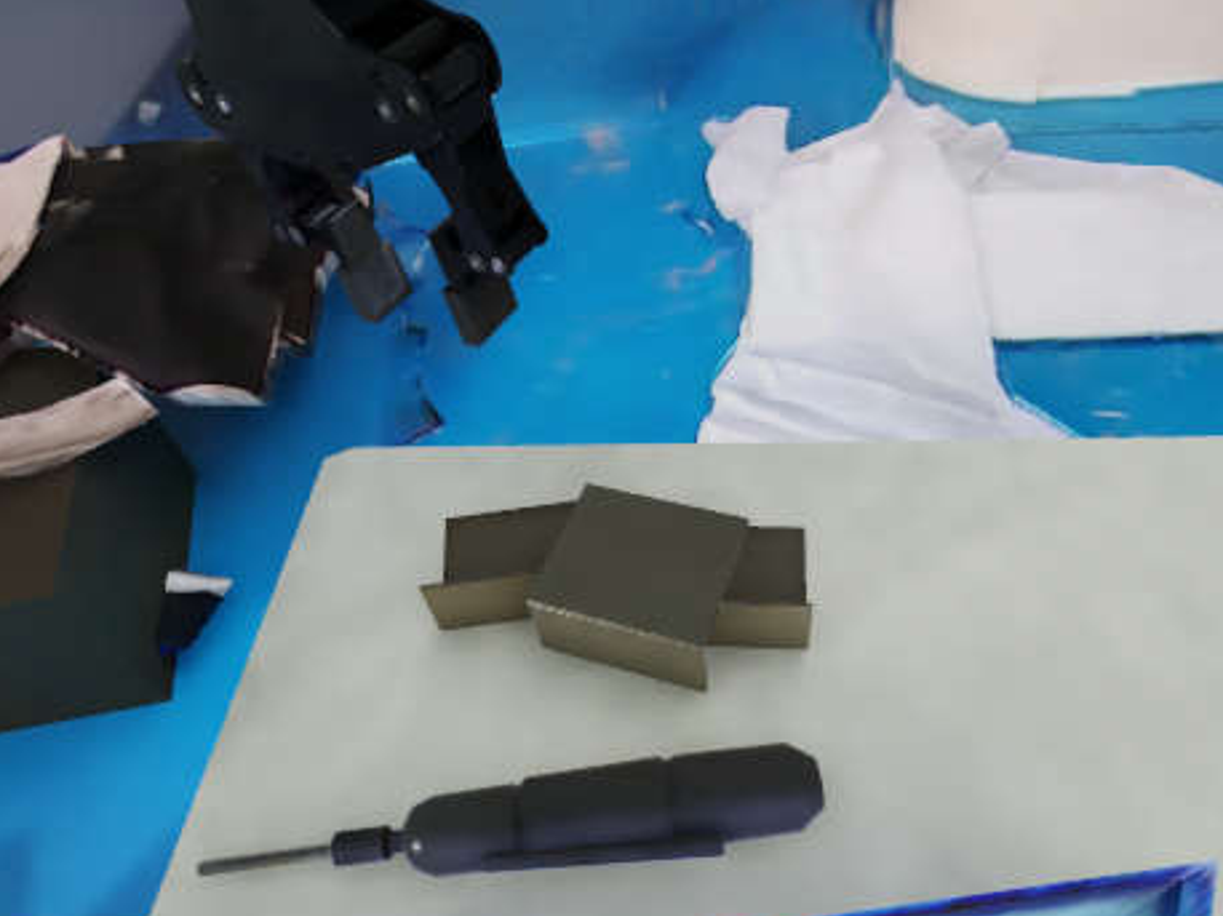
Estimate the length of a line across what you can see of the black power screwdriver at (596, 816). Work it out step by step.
Actual size ~ 24.4 cm
Edges: (203, 860), (822, 791)
Apparent size = sqrt((822 - 203)**2 + (860 - 791)**2) = 623 px
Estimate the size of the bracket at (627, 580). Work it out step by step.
Actual size ~ 7.9 cm
Edges: (547, 560), (720, 604)
Apparent size = sqrt((720 - 547)**2 + (604 - 560)**2) = 179 px
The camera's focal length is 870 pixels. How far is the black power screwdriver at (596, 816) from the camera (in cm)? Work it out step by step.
Distance from the camera = focal length * actual size / apparent size = 870 * 24.4 / 623 = 34.1 cm
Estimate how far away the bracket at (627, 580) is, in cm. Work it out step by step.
Distance from the camera = focal length * actual size / apparent size = 870 * 7.9 / 179 = 38.4 cm
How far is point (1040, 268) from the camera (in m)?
1.687
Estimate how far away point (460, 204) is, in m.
0.209
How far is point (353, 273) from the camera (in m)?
0.257
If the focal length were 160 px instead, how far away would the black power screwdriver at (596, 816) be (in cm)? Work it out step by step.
Distance from the camera = focal length * actual size / apparent size = 160 * 24.4 / 623 = 6.3 cm
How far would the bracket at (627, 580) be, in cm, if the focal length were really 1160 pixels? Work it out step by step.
Distance from the camera = focal length * actual size / apparent size = 1160 * 7.9 / 179 = 51.2 cm
